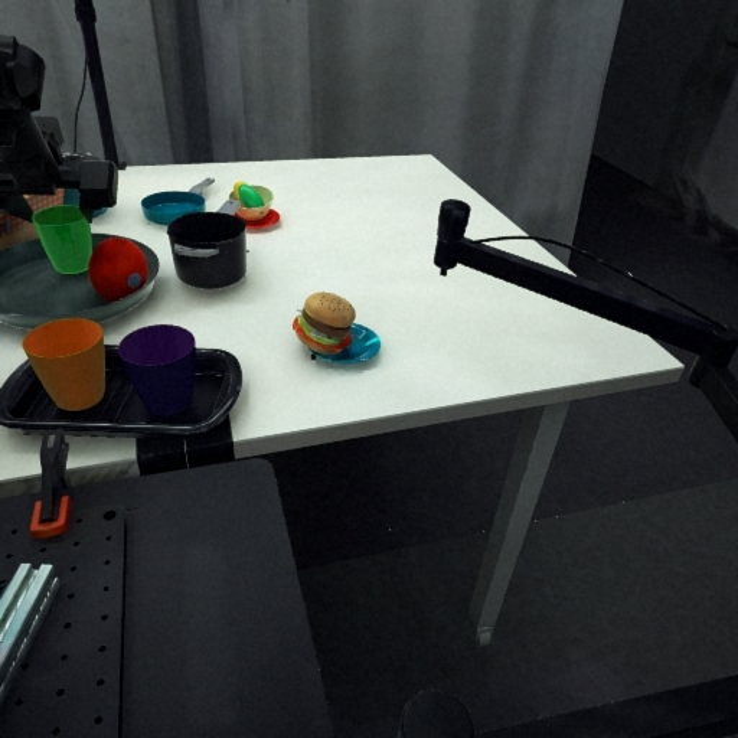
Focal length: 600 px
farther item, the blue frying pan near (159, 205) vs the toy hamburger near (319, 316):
The blue frying pan.
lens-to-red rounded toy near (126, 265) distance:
0.826 metres.
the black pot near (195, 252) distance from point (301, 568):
0.870 metres.
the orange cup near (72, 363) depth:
0.623 metres.
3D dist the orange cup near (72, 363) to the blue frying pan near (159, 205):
0.611 metres.
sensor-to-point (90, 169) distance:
0.791 metres.
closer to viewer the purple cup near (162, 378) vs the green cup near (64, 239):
The purple cup.
